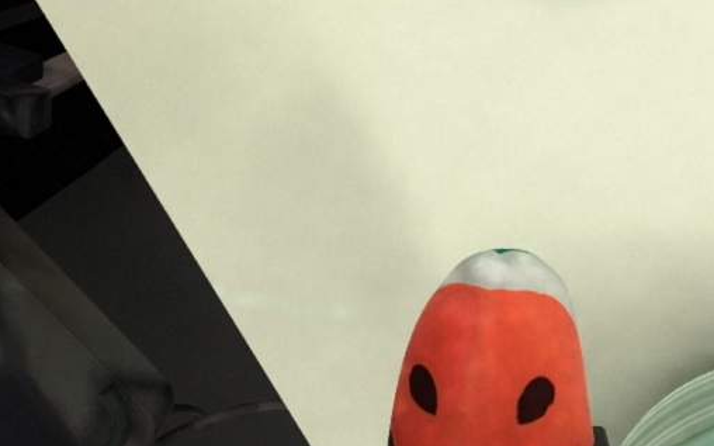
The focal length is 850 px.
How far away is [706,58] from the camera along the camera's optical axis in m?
0.275

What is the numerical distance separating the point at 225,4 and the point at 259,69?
0.073 feet

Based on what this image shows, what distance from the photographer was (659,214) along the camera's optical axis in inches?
11.69

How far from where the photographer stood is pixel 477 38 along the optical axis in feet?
0.934

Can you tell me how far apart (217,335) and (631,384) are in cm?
98.3

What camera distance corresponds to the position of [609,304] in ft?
1.027

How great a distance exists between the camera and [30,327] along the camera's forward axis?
1.139 feet

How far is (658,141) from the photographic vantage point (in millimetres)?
287

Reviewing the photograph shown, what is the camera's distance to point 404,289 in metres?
0.323

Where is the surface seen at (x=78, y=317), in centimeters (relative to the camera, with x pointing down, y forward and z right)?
(3.8, 35.5, -10.8)

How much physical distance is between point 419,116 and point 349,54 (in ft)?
0.100

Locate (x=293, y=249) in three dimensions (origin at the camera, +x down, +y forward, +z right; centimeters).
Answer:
(1.0, 32.4, -2.3)

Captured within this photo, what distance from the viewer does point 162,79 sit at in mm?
307

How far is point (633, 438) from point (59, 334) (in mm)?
220

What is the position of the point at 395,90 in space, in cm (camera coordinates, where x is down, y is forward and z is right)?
(-4.4, 29.5, 1.4)

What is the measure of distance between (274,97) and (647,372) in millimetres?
174

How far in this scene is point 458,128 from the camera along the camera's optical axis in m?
0.297
